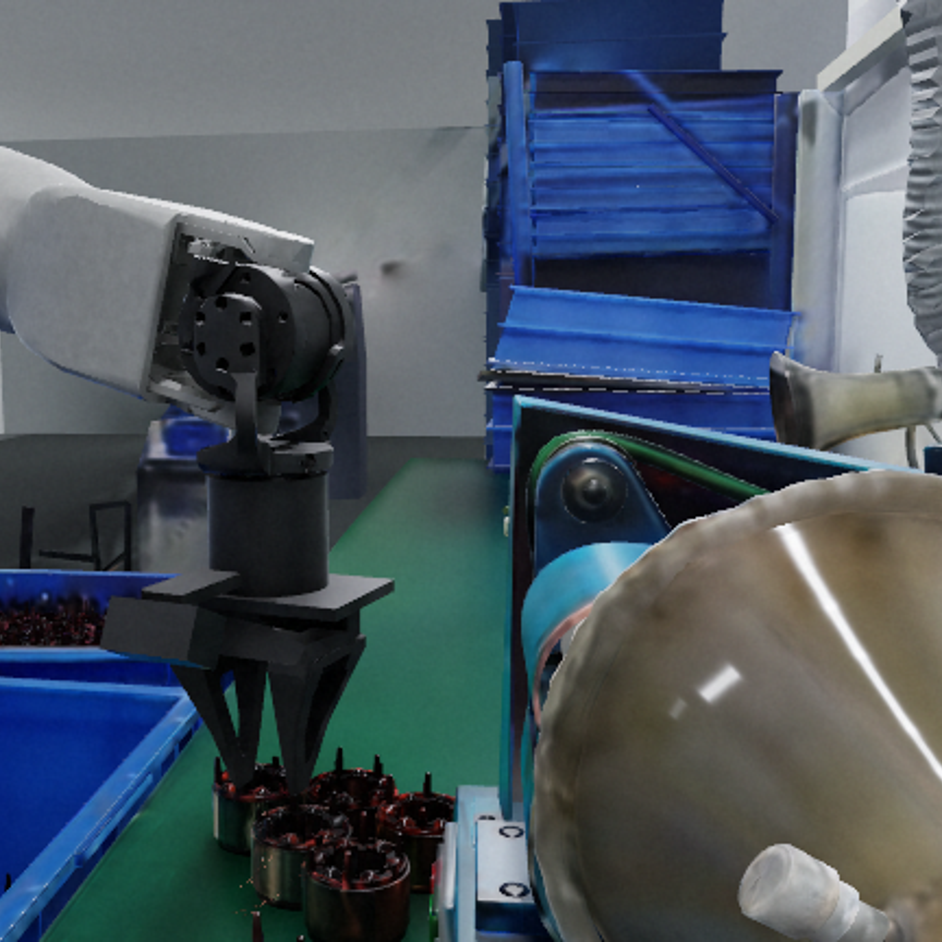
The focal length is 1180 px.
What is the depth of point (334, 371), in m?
0.567
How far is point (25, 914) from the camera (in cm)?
54.4
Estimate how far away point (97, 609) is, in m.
1.270
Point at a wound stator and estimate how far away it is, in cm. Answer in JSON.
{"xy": [341, 895], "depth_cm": 51.2}
